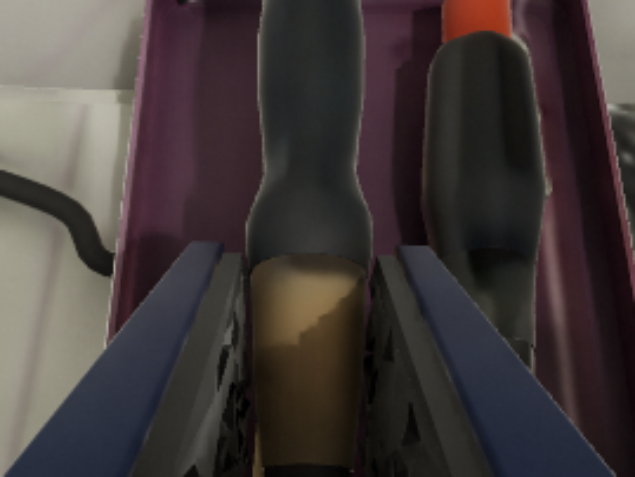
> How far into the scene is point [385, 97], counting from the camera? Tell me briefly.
Seen from the camera, point [385, 97] lies at a depth of 0.138 metres.
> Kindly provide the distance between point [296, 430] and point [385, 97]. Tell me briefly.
Between point [296, 430] and point [385, 97], the distance is 0.079 metres.
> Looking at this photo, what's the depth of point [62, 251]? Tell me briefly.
Measured from the camera, point [62, 251] is 0.140 metres away.
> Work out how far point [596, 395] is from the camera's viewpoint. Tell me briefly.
From where the picture was taken, point [596, 395] is about 0.112 metres away.
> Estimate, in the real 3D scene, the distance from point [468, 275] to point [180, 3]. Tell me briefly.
From point [468, 275] to point [180, 3] it is 0.075 metres.
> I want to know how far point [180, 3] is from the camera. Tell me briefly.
Relative to the camera, point [180, 3] sits at a depth of 0.146 metres.
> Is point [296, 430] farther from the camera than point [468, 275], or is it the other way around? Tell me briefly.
Between point [296, 430] and point [468, 275], the greater distance from the camera belongs to point [468, 275].
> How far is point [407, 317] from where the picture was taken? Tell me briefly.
From where the picture was taken, point [407, 317] is about 0.065 metres away.
